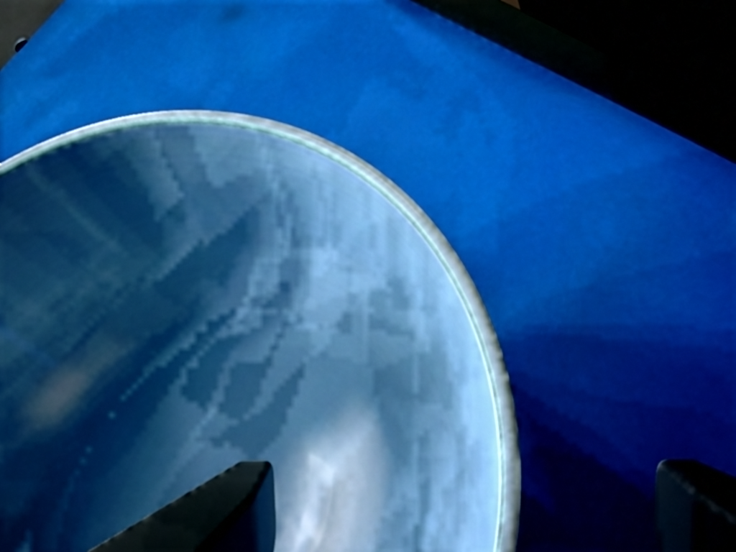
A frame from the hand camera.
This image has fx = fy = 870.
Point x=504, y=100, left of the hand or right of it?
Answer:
right
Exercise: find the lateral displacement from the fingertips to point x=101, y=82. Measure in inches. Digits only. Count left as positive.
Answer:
+4.2
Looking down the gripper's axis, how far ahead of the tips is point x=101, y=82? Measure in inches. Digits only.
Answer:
7.8
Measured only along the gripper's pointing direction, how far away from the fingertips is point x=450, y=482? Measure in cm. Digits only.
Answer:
7.2
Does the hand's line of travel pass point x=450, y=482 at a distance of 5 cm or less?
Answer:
yes
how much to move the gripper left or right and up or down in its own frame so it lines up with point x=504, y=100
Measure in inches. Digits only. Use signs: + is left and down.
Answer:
(-0.9, -1.7)
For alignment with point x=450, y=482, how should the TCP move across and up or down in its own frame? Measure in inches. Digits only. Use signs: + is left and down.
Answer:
(-0.2, +1.4)
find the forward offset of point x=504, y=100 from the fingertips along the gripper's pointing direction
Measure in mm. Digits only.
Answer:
154
